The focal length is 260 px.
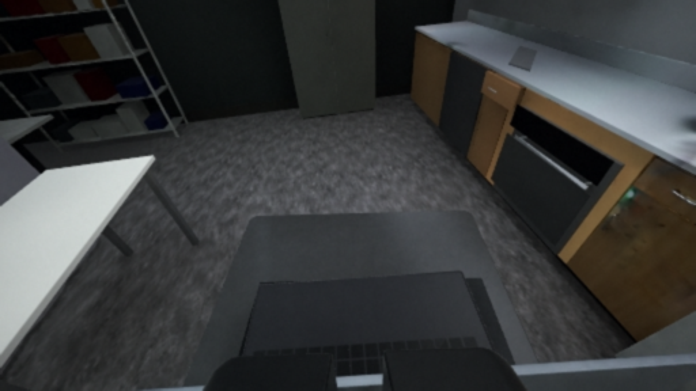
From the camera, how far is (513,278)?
62.98 inches

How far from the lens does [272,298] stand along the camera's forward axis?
16.42 inches

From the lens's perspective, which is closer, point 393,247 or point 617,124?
point 393,247

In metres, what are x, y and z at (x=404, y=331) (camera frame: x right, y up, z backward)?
(0.079, -0.191, -0.368)

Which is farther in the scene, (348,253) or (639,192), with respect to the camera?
(639,192)

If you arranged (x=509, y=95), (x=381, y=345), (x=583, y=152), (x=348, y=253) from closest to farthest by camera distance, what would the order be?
(x=381, y=345)
(x=348, y=253)
(x=583, y=152)
(x=509, y=95)

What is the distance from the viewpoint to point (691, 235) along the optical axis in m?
0.972

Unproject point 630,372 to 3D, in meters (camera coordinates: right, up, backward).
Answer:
(0.139, -0.088, -0.130)

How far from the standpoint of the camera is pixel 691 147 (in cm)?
100.3

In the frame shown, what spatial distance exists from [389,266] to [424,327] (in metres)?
0.230

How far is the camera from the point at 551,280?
1.576 meters

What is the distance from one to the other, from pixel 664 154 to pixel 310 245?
1366 millimetres

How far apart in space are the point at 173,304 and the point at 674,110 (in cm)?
283.1

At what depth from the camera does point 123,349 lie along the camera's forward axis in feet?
4.764

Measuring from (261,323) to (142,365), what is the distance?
1.548 meters

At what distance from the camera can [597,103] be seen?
131.8 centimetres

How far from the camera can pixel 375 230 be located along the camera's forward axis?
2.236 ft
